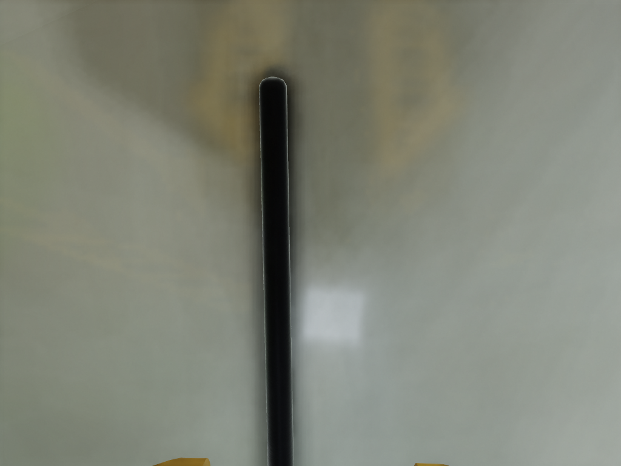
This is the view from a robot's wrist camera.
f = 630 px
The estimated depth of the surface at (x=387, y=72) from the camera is 10.2 cm.
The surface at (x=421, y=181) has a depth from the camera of 11.2 cm.
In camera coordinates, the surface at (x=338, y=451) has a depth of 15.2 cm.
